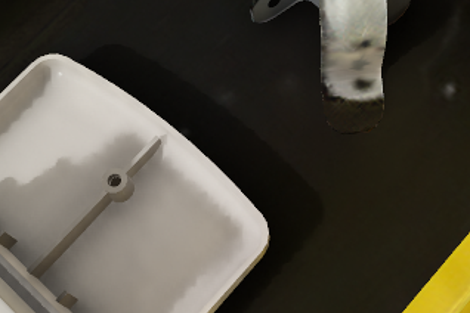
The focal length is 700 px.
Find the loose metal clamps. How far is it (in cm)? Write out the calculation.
Location: (349, 8)
Edges: (320, 60), (382, 60)
Apparent span = 382 - 320 = 62 px
True span ≈ 1.5 cm
Depth = focal length × true span / apparent span = 700 × 1.5 / 62 = 16.9 cm
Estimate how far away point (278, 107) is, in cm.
17.2
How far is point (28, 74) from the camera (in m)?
0.17
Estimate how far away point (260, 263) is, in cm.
16.0
